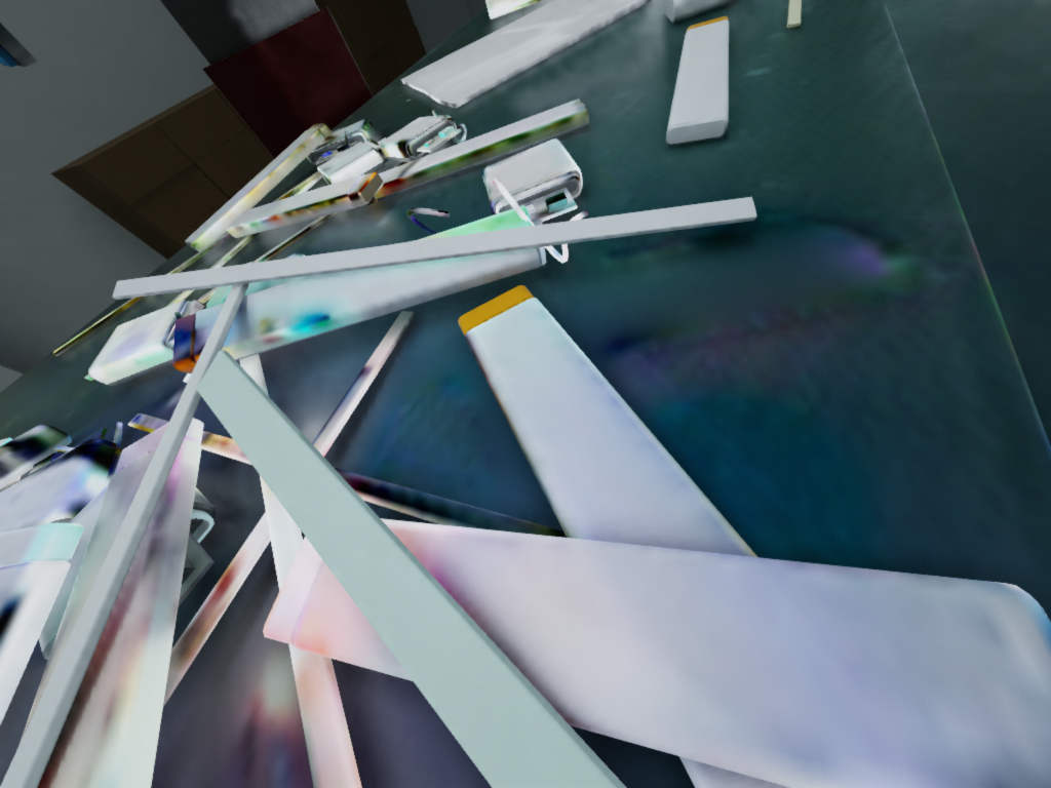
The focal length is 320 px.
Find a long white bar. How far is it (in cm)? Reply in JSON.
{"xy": [566, 449], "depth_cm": 7.2}
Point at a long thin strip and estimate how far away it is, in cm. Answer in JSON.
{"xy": [354, 259], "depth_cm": 11.4}
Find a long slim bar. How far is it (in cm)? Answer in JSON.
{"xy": [310, 207], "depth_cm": 19.0}
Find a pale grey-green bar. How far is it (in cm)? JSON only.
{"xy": [482, 716], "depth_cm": 4.3}
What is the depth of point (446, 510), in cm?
8.0
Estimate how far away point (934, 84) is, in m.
0.126
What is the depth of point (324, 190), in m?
0.195
